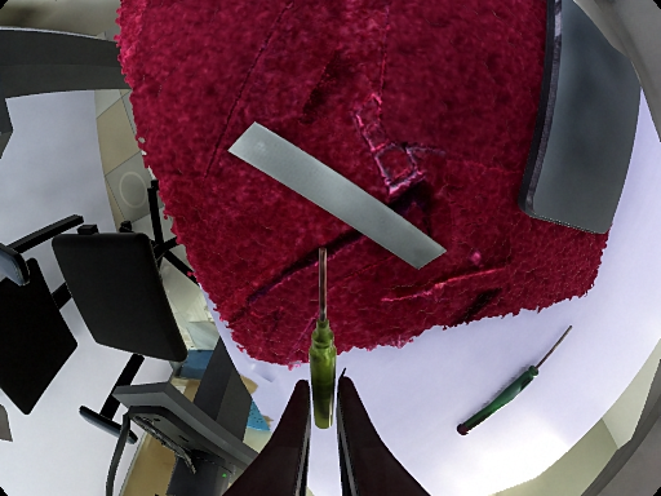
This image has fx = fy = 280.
(1) What would you say the width of the grey metal blade near (329, 184) is, in inches? Return JSON.
Solution: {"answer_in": 0.6}
(2) How far does the camera sit from the grey metal blade near (329, 184), in inches? Return JSON.
Solution: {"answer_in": 4.3}
(3) Please tell me the depth of the office chair near (89, 268) as seen from the camera. [inches] Return JSON.
Solution: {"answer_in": 23.6}
